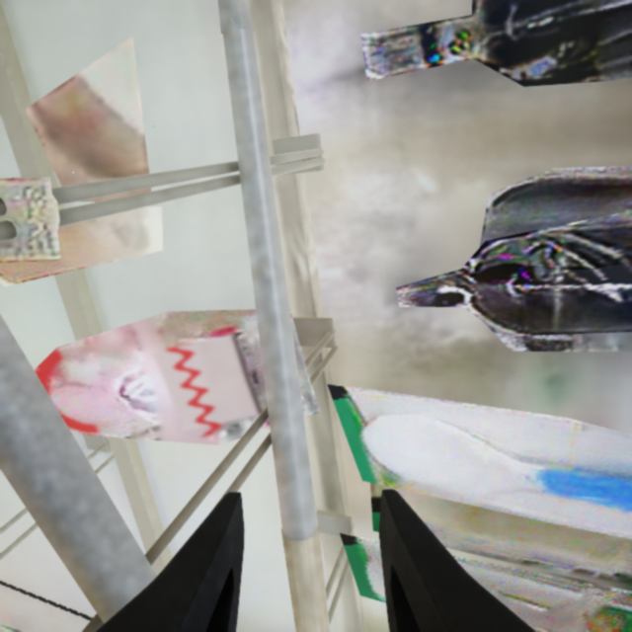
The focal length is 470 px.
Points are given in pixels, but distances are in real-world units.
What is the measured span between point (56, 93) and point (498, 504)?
334 millimetres

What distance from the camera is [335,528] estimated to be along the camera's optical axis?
17.36 inches

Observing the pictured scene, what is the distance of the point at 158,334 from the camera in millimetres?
313

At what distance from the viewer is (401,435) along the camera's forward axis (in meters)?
0.309

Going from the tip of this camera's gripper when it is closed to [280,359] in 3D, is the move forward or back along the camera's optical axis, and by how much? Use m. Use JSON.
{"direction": "forward", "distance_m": 0.130}

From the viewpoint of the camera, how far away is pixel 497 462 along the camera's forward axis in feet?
0.930

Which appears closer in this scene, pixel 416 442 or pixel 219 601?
pixel 219 601

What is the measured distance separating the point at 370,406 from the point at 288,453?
77 millimetres

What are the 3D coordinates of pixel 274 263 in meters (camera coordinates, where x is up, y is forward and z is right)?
(0.025, 0.220, -0.020)

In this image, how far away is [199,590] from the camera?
0.069 metres

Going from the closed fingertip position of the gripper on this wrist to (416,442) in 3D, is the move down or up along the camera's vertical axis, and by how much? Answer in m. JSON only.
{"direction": "down", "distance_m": 0.038}

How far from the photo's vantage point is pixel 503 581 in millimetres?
323

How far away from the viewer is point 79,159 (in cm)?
23.0

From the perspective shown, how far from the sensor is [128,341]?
1.055 ft

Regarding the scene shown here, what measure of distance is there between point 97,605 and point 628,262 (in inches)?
8.89

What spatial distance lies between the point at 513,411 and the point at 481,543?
13.3cm

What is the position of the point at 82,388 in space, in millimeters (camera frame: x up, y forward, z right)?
(-54, 350, -175)

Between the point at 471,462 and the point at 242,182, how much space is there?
21.6cm

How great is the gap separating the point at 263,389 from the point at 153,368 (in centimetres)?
8.0

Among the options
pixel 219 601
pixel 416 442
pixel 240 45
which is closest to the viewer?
pixel 219 601

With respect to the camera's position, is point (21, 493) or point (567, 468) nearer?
point (21, 493)

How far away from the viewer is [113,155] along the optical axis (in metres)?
0.221

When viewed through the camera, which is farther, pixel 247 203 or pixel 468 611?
pixel 247 203

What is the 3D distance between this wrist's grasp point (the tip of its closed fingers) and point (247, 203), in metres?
0.145

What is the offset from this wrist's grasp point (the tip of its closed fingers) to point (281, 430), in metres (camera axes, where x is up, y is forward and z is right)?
(-0.017, 0.144, -0.017)

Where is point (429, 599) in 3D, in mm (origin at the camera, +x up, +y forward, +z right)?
(-40, 66, 16)

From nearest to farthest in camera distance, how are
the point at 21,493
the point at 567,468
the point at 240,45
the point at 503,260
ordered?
the point at 21,493 → the point at 240,45 → the point at 503,260 → the point at 567,468
